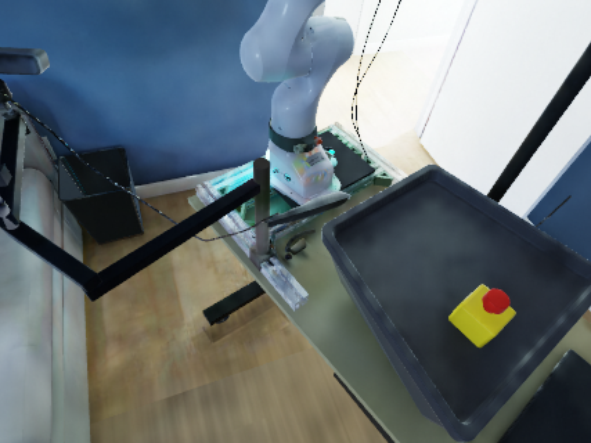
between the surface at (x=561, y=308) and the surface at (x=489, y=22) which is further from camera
the surface at (x=489, y=22)
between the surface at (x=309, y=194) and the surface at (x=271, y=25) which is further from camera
the surface at (x=309, y=194)
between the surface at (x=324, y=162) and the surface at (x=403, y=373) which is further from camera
the surface at (x=324, y=162)
